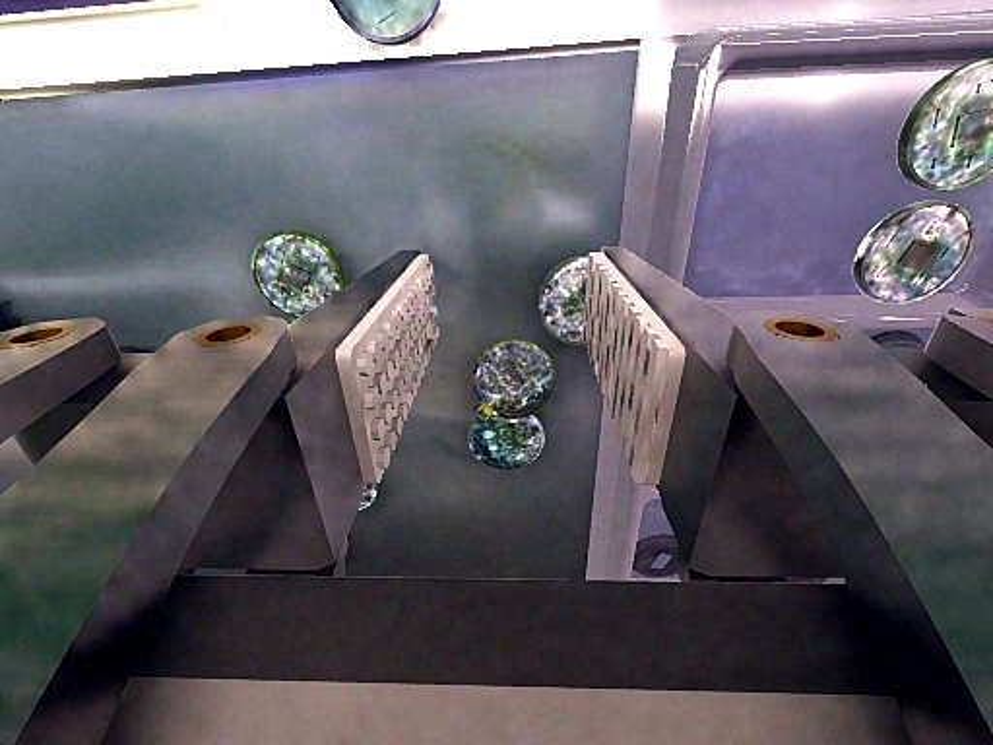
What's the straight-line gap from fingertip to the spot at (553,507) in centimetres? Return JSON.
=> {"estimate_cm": 11.0}
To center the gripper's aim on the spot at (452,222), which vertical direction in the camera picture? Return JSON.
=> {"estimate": "up"}
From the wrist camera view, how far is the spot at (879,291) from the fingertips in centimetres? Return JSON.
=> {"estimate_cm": 11.2}
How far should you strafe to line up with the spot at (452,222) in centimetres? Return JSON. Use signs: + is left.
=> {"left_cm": 1.8}
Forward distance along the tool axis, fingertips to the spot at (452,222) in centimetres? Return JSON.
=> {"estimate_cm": 3.5}
